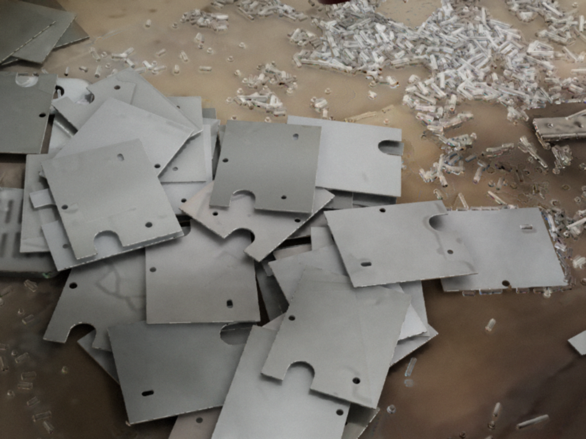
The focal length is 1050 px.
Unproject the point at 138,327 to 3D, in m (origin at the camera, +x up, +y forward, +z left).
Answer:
(-0.055, 0.539, 0.079)

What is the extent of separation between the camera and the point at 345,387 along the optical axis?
515mm

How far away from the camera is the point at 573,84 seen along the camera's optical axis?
27.91 inches

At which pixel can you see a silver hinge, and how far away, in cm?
(570,127), 67.7 cm

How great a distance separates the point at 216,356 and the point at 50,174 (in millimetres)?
154

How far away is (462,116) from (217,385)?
262 millimetres

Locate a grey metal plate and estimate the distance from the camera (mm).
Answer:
(360, 344), 533 mm

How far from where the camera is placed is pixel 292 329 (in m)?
0.537

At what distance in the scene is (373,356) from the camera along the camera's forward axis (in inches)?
20.82

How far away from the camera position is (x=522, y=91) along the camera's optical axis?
2.291 ft

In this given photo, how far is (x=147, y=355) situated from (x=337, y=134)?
196 mm

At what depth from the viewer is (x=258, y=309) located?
55.2cm

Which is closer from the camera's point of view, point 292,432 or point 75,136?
point 292,432

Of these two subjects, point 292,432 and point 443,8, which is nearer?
point 292,432

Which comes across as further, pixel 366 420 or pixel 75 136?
pixel 75 136

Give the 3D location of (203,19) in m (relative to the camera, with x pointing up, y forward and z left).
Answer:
(0.139, 0.729, 0.062)

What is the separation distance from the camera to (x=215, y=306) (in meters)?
0.551

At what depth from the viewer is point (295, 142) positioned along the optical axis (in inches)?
24.88

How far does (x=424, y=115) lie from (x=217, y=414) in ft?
0.851
